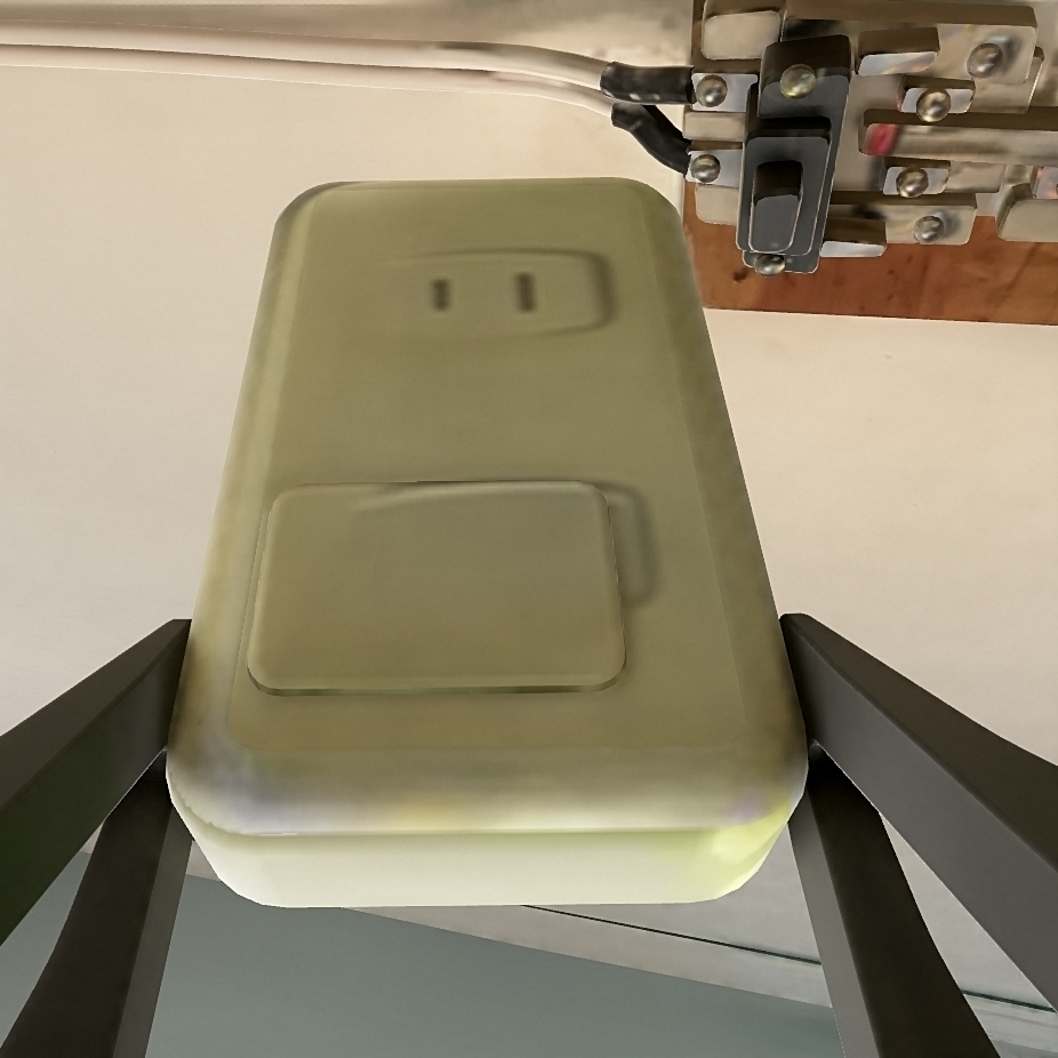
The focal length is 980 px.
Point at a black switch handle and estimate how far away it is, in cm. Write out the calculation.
Location: (793, 177)
Endpoints: (771, 253), (807, 38)
Apparent span = sqrt((807 - 771)**2 + (253 - 38)**2) = 218 px
True span ~ 3.8 cm
Depth = focal length * true span / apparent span = 980 * 3.8 / 218 = 17.1 cm
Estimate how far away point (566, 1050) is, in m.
0.946
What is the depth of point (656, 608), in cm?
10.5
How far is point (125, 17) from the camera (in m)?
0.246
